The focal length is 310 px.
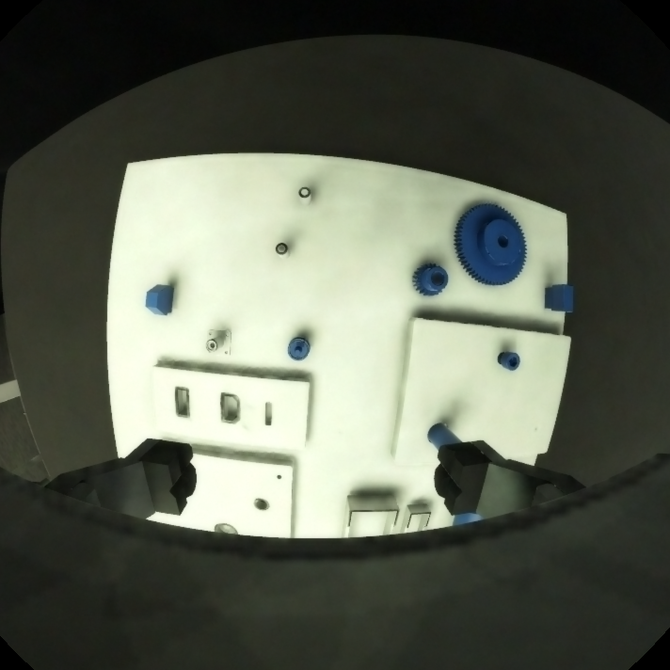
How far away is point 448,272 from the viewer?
0.21 m

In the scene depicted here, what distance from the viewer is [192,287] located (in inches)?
7.85

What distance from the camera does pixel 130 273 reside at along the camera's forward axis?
195mm

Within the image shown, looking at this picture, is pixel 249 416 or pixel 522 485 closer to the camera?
pixel 522 485

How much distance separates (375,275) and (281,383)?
0.10 meters

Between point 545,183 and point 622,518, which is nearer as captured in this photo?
point 622,518

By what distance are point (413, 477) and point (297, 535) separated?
0.11m

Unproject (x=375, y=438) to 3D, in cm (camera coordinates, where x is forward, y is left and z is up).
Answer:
(21.9, -3.1, -7.8)

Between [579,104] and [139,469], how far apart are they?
0.48 metres

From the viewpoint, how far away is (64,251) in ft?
0.63

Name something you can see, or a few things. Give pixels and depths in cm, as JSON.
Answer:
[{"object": "small blue gear", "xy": [430, 285], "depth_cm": 18.9}, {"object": "blue block", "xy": [155, 298], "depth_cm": 17.3}, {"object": "large blue disc", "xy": [483, 258], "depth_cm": 20.0}]

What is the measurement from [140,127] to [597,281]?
17.82 inches

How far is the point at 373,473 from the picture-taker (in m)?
0.22

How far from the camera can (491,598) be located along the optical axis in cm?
2.3

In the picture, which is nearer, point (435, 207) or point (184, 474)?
point (184, 474)

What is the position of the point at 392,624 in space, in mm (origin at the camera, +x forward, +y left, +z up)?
(22, -6, -31)

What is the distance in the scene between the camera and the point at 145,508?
6.5cm

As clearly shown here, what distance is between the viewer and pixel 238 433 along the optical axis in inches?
8.01
